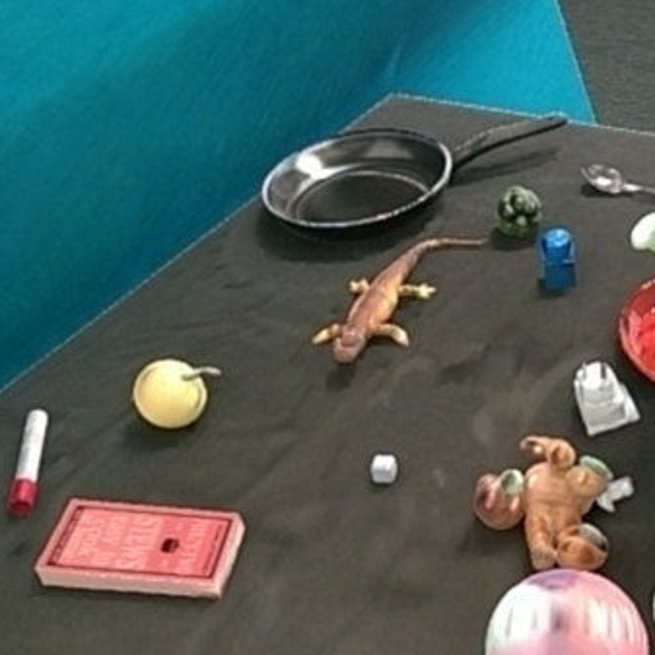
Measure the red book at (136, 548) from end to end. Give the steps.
Actual span ≈ 16.6 cm
Edges: (50, 541), (234, 557)
Span in pixels = √((234 − 50)² + (557 − 541)²) = 185 px
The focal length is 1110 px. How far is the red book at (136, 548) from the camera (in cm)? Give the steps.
Distance from the camera = focal length × actual span / span in pixels = 1110 × 16.6 / 185 = 99.6 cm
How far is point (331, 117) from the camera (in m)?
1.541
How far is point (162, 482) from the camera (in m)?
1.030
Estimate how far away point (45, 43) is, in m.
1.060
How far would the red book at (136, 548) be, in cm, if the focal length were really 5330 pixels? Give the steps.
Distance from the camera = focal length × actual span / span in pixels = 5330 × 16.6 / 185 = 478.3 cm
